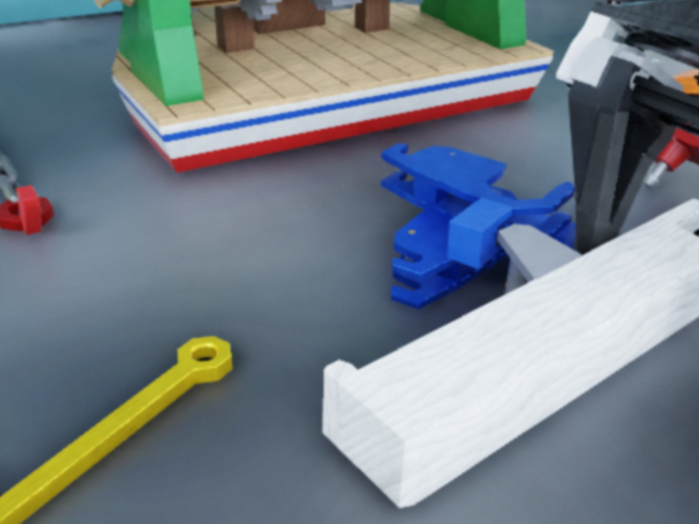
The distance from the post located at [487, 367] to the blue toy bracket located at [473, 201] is 117 millimetres.
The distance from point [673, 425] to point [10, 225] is 317 millimetres.
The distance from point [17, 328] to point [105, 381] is 56 millimetres.
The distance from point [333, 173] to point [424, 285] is 131 millimetres.
